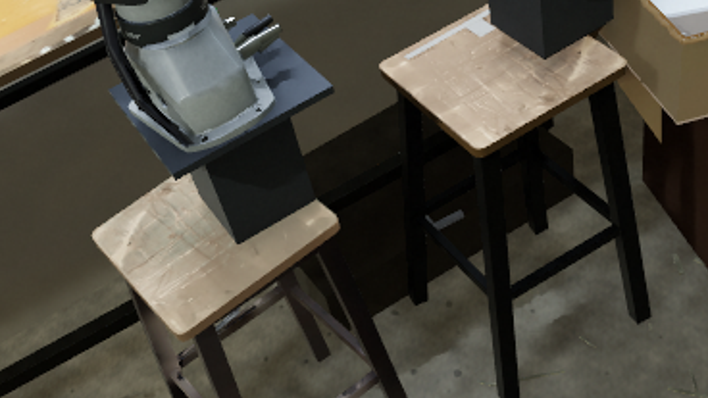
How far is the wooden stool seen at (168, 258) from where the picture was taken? That's 145 cm.
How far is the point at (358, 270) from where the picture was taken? That's 203 cm.
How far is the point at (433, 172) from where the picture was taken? That's 219 cm.
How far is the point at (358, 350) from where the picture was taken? That's 171 cm.
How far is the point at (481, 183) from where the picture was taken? That's 157 cm.
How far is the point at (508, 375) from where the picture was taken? That's 184 cm.
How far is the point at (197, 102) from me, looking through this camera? Roughly 124 cm.
